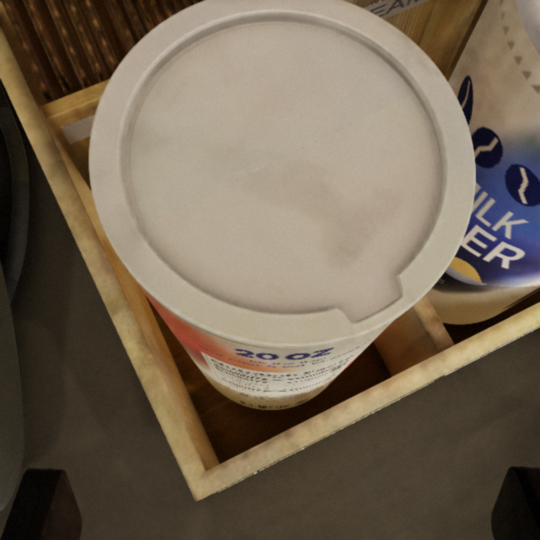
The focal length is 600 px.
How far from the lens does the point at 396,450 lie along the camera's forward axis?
28.2 cm

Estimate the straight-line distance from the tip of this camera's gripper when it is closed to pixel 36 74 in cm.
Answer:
14.6

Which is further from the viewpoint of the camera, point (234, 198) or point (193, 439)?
point (193, 439)

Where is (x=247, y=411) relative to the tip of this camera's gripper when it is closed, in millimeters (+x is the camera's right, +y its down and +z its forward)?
(-14, 30, 148)

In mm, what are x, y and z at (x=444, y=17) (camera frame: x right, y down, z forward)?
(76, -110, 263)

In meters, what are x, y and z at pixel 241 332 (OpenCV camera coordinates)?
(-0.005, 0.011, 0.109)

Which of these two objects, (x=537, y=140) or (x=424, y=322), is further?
(x=424, y=322)

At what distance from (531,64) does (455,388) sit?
0.631 ft

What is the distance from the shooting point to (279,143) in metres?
0.123

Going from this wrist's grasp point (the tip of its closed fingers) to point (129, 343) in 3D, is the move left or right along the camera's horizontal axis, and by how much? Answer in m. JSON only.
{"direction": "left", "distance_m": 0.049}

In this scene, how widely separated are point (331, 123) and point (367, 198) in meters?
0.018

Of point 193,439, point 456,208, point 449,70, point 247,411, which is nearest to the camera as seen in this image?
point 456,208

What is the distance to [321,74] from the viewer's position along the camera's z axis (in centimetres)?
12.8

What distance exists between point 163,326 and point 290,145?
0.184 meters

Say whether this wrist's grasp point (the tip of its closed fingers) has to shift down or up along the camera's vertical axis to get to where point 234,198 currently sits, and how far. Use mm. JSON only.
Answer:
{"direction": "up", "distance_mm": 50}

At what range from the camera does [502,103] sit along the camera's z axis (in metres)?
0.146

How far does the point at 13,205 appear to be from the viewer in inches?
11.95

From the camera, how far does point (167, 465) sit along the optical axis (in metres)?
0.280

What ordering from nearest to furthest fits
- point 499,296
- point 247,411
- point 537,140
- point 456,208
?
point 456,208
point 537,140
point 499,296
point 247,411

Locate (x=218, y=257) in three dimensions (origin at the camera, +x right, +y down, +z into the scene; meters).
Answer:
(-0.010, -0.002, 0.116)

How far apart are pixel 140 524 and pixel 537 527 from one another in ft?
0.689

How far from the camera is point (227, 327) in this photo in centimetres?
10.9

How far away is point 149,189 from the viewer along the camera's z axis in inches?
4.72

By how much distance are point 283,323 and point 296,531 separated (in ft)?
0.638

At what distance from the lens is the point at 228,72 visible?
5.03 inches

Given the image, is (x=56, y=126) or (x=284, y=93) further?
(x=56, y=126)

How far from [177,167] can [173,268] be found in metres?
0.021
